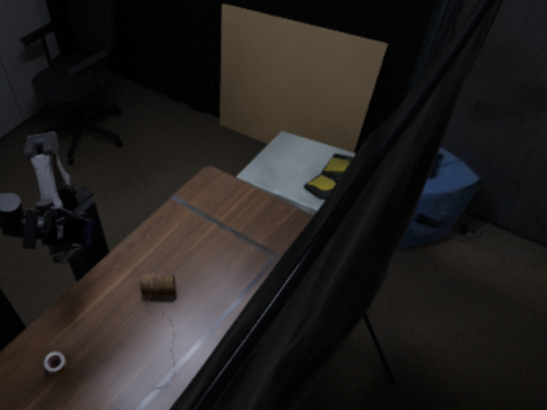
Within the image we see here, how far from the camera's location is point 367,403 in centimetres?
223.4

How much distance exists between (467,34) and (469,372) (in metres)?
1.867

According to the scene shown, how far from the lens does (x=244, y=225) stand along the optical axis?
1.726 m

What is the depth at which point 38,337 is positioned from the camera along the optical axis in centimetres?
132.4

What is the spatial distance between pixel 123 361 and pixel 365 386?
4.320 feet

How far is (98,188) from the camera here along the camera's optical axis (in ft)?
9.795

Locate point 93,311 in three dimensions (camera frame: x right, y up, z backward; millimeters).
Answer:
(-579, -348, -1417)

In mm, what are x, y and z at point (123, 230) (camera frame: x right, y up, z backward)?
(-908, -156, -2763)

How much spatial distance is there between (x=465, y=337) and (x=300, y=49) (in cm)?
163.4

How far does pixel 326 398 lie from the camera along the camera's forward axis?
222.2 cm

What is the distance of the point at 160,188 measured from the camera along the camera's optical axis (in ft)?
9.928

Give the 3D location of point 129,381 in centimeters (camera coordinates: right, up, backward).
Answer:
(-41.2, -52.0, -127.6)

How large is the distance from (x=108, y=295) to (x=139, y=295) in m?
0.105

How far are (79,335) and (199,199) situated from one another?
69.1 centimetres

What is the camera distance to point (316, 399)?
2.210 meters

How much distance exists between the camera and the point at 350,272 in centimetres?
132.0

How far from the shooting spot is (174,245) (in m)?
1.637

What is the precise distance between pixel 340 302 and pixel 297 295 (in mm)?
579
